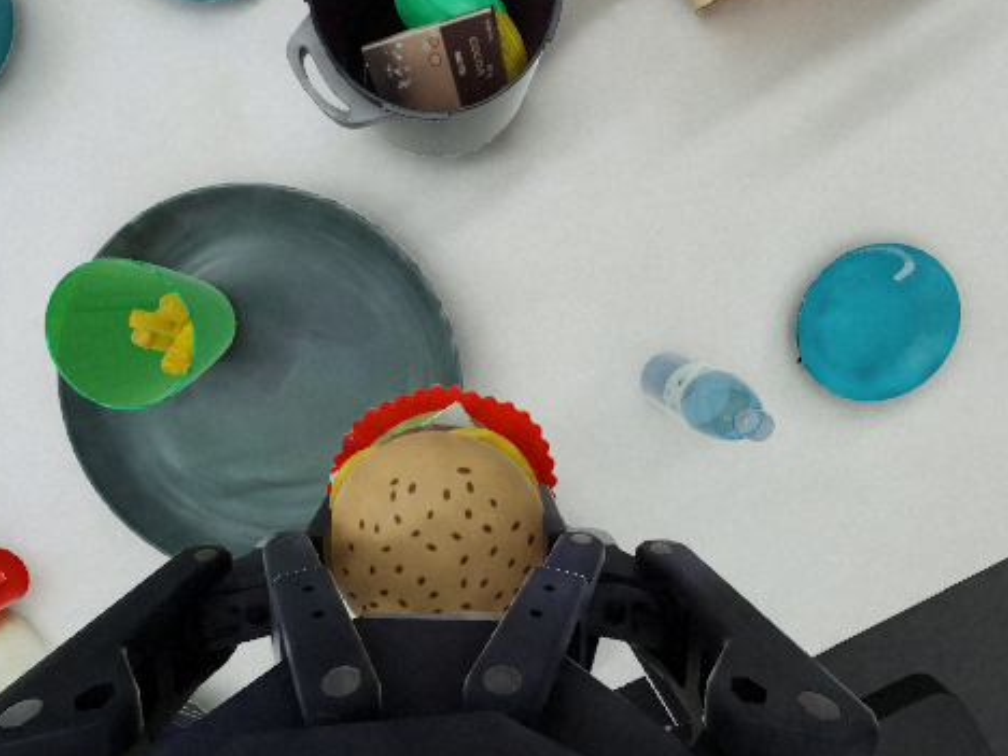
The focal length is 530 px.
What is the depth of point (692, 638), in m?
0.110
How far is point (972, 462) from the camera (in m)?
0.352
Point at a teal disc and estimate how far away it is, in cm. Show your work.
Position in the image: (894, 300)
Edges: (796, 323), (960, 323)
Span in the image = 960 - 796 = 164 px
True span ≈ 9.9 cm
Depth = focal length × true span / span in the image = 530 × 9.9 / 164 = 32.0 cm
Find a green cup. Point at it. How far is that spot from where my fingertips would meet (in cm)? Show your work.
Where the fingertips would meet: pixel (440, 508), depth ≈ 18.6 cm
Green cup: pixel (87, 322), depth ≈ 29.3 cm
Ahead = object depth - fingertip depth = 29.3 - 18.6 = 10.7 cm
Right of the fingertips ≈ -19.9 cm
Down from the fingertips ≈ -7.4 cm
Straight-line distance = √(ahead² + right² + down²) = √(10.7² + (-19.9)² + (-7.4)²) = 23.8 cm
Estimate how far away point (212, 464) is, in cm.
36.3
